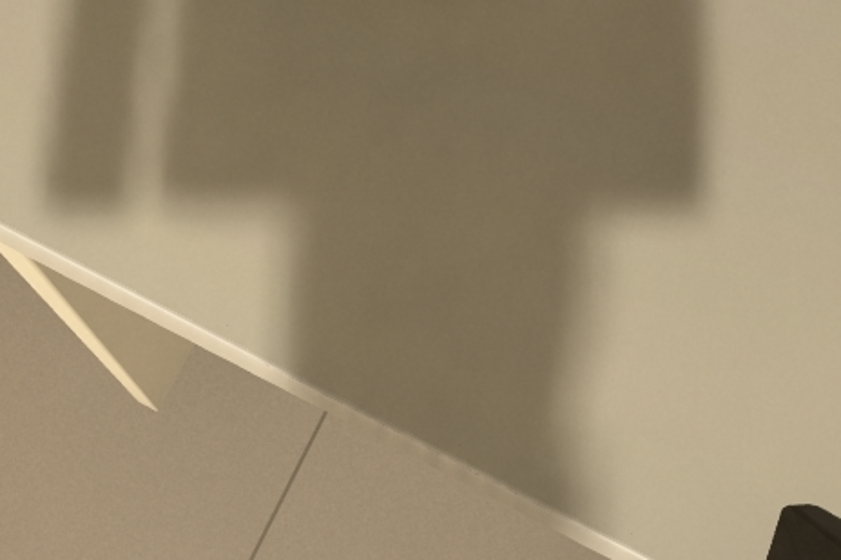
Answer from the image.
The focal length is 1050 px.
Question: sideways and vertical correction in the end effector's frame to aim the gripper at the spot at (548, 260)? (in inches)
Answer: right 2.6 in, down 1.8 in

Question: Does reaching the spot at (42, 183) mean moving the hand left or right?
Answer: left

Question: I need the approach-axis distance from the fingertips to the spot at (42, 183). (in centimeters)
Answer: 15.2 cm

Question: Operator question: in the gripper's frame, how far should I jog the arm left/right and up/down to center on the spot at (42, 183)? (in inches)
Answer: left 2.2 in, down 1.3 in

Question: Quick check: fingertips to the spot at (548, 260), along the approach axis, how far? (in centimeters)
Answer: 13.9 cm

